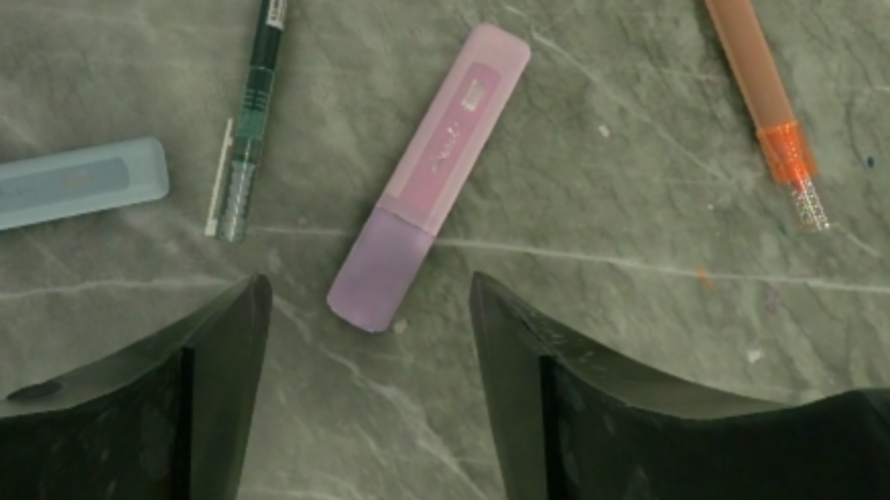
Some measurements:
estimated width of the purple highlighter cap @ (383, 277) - 2.3 centimeters.
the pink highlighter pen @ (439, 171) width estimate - 2.3 centimeters.
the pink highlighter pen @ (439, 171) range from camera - 17.9 centimeters.
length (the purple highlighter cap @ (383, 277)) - 4.0 centimeters.
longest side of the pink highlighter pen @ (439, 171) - 7.9 centimeters.
